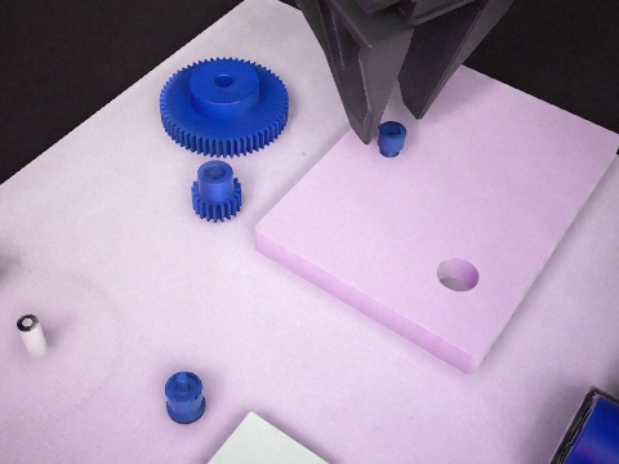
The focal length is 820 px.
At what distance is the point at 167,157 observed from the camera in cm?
38.3

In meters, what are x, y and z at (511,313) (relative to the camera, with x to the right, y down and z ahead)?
(0.081, 0.033, 0.330)

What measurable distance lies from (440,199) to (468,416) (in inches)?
3.83

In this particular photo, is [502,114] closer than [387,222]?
No

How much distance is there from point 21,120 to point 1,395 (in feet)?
0.513

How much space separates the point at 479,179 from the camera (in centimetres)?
36.4

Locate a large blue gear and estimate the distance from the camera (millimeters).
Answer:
(195, 103), 385 millimeters

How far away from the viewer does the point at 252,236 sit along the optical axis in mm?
355

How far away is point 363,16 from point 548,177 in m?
0.130

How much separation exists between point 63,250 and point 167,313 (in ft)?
0.183

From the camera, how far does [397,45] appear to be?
0.959 ft

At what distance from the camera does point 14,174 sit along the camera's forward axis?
1.219 ft

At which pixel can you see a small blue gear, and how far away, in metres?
(213, 192), 0.349 metres

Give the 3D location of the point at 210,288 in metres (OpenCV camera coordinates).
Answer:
(-0.040, 0.023, 0.337)

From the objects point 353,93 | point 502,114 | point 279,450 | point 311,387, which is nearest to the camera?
point 279,450

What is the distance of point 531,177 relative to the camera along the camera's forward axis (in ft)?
1.204

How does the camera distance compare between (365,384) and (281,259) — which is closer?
(365,384)

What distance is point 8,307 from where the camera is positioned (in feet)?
1.069

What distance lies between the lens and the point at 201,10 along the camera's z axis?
46.7 centimetres
